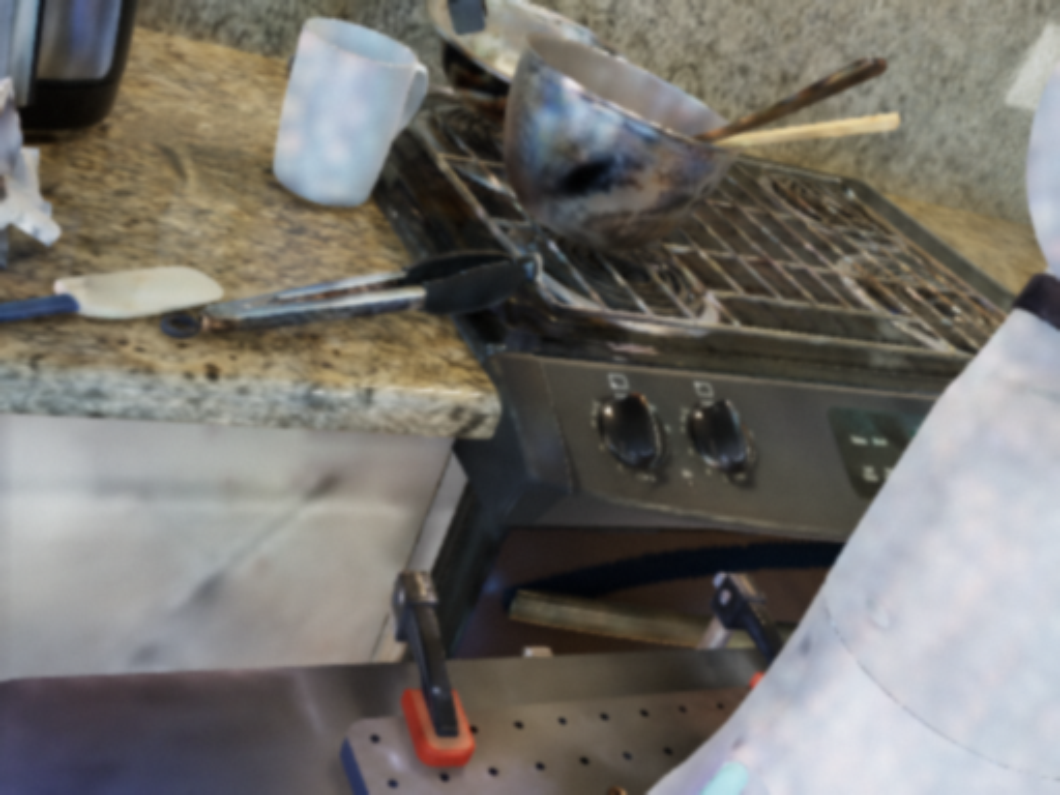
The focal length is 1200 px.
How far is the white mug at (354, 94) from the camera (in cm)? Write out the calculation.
True size ≈ 14.7 cm
Edge pixels: (326, 204), (372, 29)
Apparent size = √((372 − 326)² + (204 − 29)²) = 181 px
Distance from the camera = focal length × true size / apparent size = 1200 × 14.7 / 181 = 97.5 cm
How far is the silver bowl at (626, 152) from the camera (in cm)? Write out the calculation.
True size ≈ 17.1 cm
Edge pixels: (507, 104), (703, 202)
Apparent size = √((703 − 507)² + (202 − 104)²) = 219 px
Distance from the camera = focal length × true size / apparent size = 1200 × 17.1 / 219 = 93.7 cm
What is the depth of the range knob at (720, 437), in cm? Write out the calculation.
True size ≈ 5.4 cm
Edge pixels: (705, 406), (739, 474)
Apparent size = √((739 − 705)² + (474 − 406)²) = 76 px
Distance from the camera = focal length × true size / apparent size = 1200 × 5.4 / 76 = 85.3 cm
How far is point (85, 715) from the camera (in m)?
0.52
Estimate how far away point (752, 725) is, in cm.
43.4
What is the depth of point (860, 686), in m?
0.40
